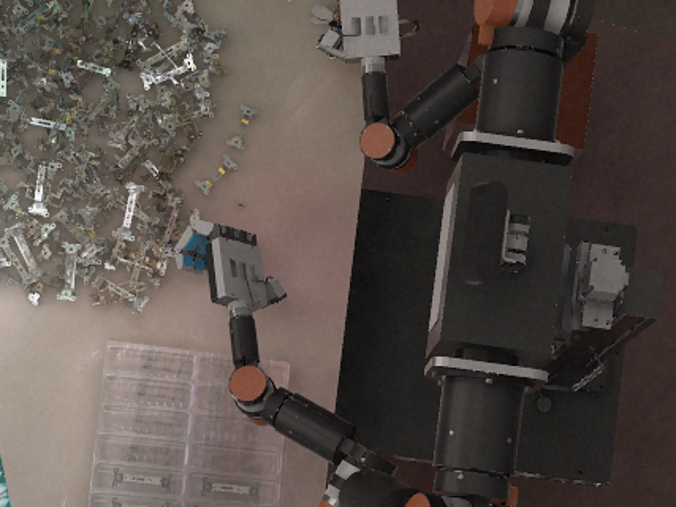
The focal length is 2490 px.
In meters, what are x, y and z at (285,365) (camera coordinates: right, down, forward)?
(-0.093, 0.199, 4.432)

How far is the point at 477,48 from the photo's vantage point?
5020mm

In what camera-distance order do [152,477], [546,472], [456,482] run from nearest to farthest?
[456,482] → [152,477] → [546,472]

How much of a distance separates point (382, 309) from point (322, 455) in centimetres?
70.0

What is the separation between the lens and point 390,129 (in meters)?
4.41

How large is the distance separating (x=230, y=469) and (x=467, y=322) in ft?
2.21

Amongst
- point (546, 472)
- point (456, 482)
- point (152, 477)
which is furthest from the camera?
point (546, 472)

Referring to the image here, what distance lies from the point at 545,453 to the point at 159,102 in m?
1.05

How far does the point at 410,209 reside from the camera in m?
4.94

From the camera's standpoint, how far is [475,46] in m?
5.02

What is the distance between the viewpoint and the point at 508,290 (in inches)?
155.43

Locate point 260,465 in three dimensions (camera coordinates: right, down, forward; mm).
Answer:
(-138, 375, 4411)

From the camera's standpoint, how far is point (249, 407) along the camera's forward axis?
14.091ft

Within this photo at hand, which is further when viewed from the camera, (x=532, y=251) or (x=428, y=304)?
(x=428, y=304)

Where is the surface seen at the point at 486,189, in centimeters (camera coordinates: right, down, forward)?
(22.7, -9.8, 379.6)

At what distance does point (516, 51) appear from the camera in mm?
4061

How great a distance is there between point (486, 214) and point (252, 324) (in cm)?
67.3

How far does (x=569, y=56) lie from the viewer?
421.5cm

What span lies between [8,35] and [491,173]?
1.06m

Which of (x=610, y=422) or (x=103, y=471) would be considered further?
(x=610, y=422)

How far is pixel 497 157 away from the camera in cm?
398.1

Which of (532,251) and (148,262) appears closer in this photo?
(532,251)

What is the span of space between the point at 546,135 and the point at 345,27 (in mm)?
554
